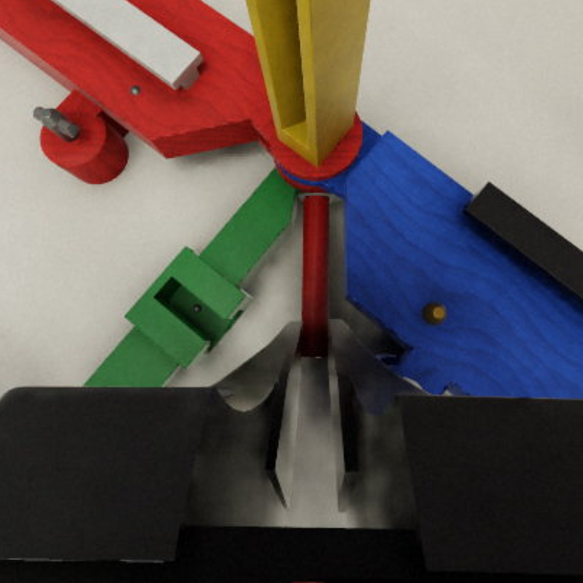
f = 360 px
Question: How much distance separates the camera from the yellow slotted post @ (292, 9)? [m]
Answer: About 0.080 meters.

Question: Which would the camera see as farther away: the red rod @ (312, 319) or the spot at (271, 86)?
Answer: The red rod @ (312, 319).

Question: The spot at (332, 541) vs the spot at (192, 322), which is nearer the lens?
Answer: The spot at (332, 541).

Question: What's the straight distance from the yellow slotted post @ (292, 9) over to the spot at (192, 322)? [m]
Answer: About 0.117 meters.

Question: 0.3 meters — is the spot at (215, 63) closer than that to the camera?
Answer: Yes.

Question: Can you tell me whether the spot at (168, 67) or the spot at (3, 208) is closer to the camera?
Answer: The spot at (168, 67).

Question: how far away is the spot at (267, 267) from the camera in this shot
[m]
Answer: About 0.163 meters.

